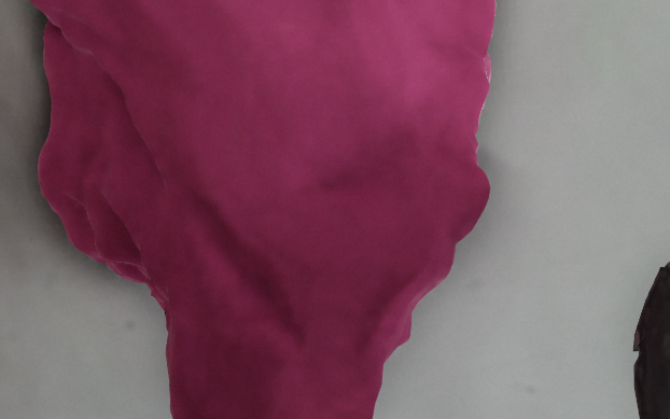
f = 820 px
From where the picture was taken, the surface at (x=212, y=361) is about 8.6 centimeters away.
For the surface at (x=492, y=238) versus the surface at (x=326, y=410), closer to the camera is the surface at (x=326, y=410).
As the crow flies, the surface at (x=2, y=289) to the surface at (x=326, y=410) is 6.6 centimeters.
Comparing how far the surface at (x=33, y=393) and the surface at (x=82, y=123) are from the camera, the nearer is the surface at (x=82, y=123).
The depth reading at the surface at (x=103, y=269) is 12.5 centimeters.
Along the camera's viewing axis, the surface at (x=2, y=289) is 12.6 centimeters out.
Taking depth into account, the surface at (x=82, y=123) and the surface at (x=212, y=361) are 3.6 centimeters apart.
